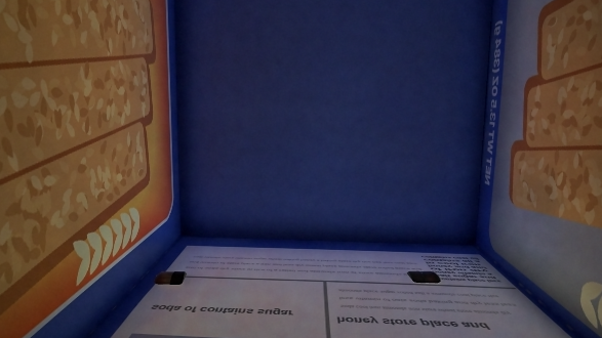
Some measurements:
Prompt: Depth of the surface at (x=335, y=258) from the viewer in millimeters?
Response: ~121 millimetres

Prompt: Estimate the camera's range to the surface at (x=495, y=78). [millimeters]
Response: ~123 millimetres

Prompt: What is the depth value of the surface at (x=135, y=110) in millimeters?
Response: ~99 millimetres

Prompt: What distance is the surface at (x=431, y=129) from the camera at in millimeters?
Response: ~129 millimetres

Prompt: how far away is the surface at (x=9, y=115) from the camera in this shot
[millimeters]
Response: ~56 millimetres

